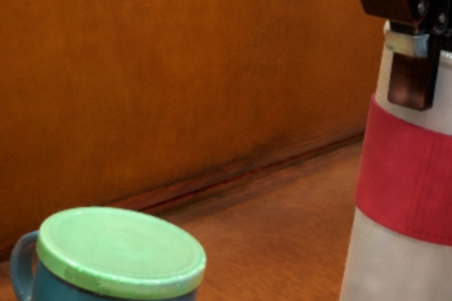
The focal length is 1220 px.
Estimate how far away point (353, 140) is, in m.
1.15
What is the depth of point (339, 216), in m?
0.96
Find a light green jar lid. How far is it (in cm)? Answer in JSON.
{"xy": [131, 266], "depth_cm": 58.1}
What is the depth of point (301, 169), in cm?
108.0
